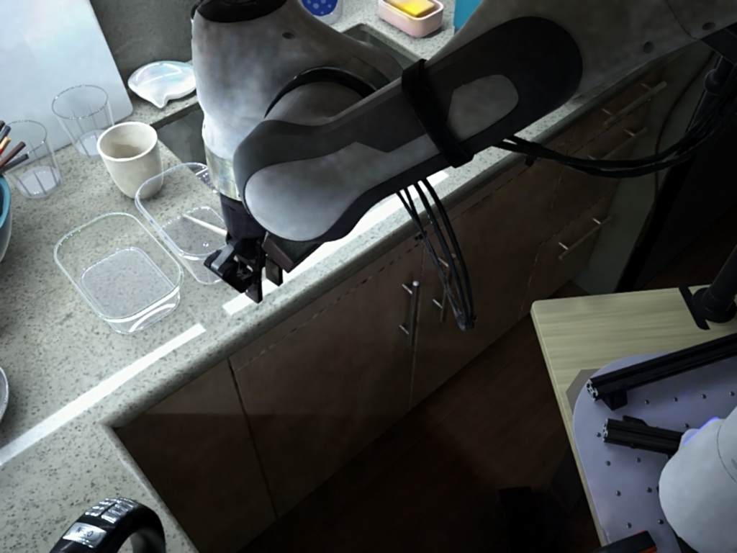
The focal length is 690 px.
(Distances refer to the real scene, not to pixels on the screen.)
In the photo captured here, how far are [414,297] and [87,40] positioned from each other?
0.71 m

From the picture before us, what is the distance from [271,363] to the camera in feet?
3.63

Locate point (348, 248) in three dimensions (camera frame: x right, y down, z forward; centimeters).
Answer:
(-3.0, -4.4, 105.4)

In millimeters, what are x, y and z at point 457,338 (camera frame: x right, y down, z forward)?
(212, 149, 1640)

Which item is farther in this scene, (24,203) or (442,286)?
(442,286)

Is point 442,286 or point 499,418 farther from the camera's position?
point 499,418

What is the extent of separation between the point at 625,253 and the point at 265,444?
44.95 inches

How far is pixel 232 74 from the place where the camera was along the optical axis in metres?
0.52

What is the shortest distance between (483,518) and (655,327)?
82.3 cm

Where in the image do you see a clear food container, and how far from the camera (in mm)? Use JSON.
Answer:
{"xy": [133, 273], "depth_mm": 1018}

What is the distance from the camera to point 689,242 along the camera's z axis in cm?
210.3

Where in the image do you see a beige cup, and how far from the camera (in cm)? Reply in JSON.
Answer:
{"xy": [124, 160], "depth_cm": 104.0}

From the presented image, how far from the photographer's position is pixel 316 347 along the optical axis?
46.35 inches

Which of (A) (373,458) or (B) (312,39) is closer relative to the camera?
(B) (312,39)

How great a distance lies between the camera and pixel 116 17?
120.9 centimetres

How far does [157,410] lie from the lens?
97.2cm

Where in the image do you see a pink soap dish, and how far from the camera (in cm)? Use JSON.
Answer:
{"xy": [386, 14], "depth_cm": 143.3}

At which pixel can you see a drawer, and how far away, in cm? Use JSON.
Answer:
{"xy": [555, 250], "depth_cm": 174.3}

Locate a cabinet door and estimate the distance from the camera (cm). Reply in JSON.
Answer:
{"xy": [316, 368], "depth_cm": 122.5}

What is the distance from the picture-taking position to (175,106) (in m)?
1.27

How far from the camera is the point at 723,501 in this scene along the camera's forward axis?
723 millimetres

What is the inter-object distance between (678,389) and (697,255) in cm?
138.9
